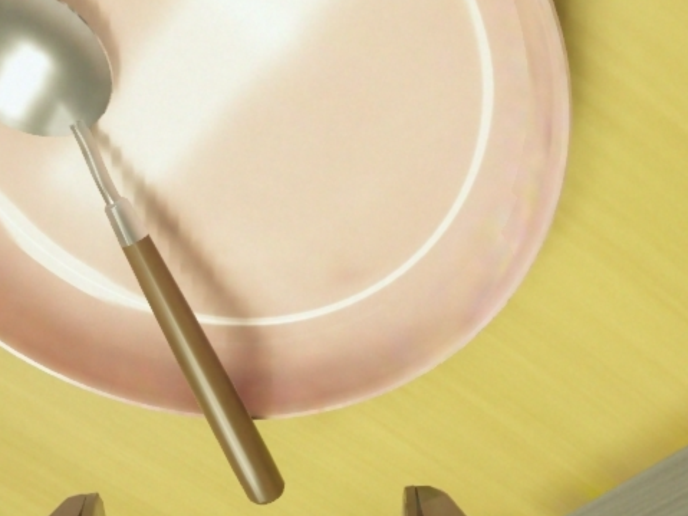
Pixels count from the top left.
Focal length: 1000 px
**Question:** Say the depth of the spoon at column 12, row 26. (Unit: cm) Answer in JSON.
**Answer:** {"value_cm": 28.3}

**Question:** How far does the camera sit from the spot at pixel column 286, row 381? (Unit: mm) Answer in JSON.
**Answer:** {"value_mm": 343}

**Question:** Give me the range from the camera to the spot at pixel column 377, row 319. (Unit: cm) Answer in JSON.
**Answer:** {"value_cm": 33.6}

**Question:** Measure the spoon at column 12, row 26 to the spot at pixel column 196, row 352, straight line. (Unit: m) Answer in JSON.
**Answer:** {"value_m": 0.113}

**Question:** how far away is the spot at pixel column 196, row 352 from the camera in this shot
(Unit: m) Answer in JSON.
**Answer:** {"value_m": 0.317}

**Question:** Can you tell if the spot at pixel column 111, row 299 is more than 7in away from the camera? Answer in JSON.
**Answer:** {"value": true}

